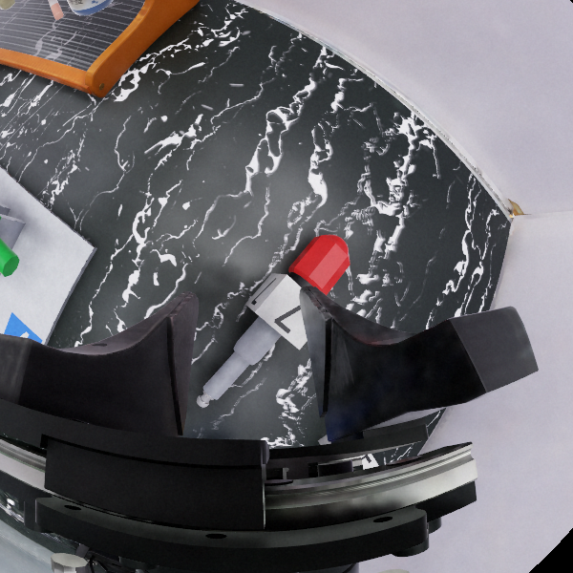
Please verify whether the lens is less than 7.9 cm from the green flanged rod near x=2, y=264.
No.
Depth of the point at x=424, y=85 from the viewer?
~28 cm.
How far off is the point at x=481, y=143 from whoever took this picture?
~31 cm.
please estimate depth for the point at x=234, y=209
~23 cm.
